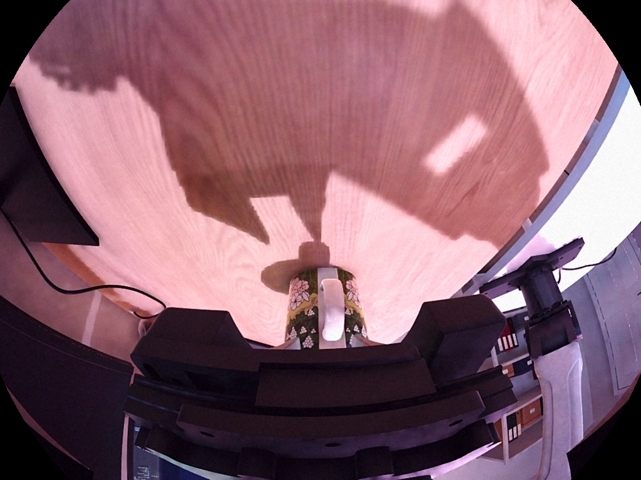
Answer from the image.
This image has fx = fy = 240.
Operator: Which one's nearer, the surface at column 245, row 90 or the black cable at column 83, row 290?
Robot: the surface at column 245, row 90
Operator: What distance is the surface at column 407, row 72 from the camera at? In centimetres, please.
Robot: ~8.6 centimetres
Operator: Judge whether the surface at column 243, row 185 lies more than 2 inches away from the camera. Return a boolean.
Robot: true
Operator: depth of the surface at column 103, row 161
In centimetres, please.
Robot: ~10.7 centimetres
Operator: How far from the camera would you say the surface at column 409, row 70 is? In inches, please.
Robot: ~3.3 inches
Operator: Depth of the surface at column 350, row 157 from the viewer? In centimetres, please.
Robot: ~12.7 centimetres
